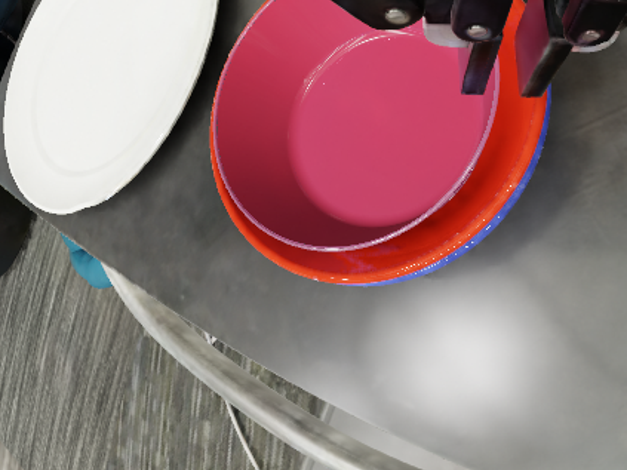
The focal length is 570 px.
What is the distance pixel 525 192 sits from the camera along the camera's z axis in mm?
220

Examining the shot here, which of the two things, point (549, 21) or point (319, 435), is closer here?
point (549, 21)

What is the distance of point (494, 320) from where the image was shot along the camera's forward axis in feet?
0.72

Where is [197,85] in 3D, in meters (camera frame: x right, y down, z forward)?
(-0.069, -0.086, 0.322)

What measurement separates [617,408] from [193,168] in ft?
0.80

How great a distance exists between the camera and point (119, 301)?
1.56 m

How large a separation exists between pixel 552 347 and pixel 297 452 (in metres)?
1.11

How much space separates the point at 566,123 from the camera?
0.701 feet

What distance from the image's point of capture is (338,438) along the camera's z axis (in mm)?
349

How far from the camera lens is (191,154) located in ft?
1.03

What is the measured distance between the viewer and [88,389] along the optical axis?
159.0cm

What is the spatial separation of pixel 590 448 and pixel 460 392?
0.192 ft

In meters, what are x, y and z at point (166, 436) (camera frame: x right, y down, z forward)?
(-0.393, 0.534, 1.413)

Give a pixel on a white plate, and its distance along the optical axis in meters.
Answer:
[82, 77], 0.377 meters

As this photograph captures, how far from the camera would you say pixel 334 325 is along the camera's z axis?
25.7 cm

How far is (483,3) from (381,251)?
134mm
